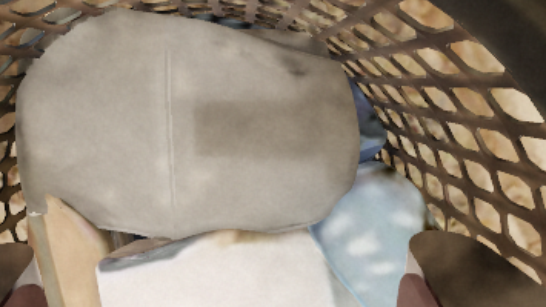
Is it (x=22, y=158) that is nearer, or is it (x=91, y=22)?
(x=91, y=22)

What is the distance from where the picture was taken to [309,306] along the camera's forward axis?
0.30 meters

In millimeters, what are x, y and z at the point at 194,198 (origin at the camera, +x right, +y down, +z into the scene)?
(-61, 34, 278)

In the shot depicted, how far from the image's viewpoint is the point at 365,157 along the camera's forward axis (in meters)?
0.35

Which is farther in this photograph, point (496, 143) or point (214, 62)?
point (496, 143)

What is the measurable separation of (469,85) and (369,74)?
0.10 m

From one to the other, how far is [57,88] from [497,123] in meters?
0.28

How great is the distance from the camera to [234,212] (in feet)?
0.95

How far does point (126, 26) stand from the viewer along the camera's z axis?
245mm

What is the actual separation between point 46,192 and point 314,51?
241 millimetres

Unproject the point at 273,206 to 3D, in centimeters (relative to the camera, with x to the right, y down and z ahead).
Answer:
(-0.1, 4.2, 29.5)

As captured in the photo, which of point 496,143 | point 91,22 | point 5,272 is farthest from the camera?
point 496,143

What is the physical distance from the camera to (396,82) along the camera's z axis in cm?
24.9

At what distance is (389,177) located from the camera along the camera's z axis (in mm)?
299

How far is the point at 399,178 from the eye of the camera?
301 mm

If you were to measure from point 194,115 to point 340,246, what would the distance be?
0.523 feet

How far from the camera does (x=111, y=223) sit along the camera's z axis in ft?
0.98
